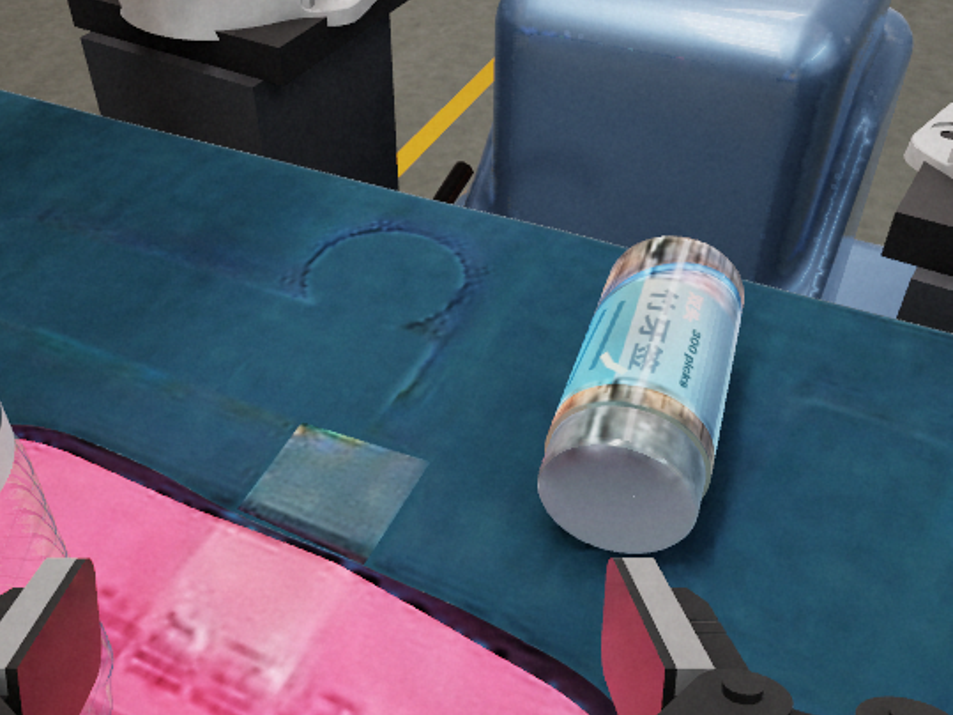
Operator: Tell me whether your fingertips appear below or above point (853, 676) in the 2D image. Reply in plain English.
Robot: In the 2D image, the fingertips are above point (853, 676).
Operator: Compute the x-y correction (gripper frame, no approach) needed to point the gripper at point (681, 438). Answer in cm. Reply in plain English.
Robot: The sideways and vertical offset from the gripper's axis to point (681, 438) is 10 centimetres right and 2 centimetres down.
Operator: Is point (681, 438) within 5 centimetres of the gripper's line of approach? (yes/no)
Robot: no
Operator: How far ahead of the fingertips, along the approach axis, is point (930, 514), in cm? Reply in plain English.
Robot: In the gripper's forward direction, the gap from the tips to point (930, 514) measures 16 centimetres.
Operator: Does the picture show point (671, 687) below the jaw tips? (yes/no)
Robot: Yes.
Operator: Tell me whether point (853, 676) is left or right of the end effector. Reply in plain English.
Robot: Point (853, 676) lies to the gripper's right.
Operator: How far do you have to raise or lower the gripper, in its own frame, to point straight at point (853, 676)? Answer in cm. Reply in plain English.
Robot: The up/down offset of point (853, 676) from the tool axis, in the tool frame, is 8 centimetres down.
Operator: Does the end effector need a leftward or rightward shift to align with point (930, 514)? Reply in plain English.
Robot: Relative to my fingers, point (930, 514) is on my right.
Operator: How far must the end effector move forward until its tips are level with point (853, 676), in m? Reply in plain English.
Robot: Along the gripper's pointing direction, point (853, 676) lies ahead of the fingertips by 0.11 metres.
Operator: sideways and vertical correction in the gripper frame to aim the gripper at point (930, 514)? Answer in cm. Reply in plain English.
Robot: The sideways and vertical offset from the gripper's axis to point (930, 514) is 19 centimetres right and 5 centimetres down.
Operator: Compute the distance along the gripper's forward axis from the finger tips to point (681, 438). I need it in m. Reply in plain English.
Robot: The remaining forward travel before the fingers are even with point (681, 438) is 0.14 metres.
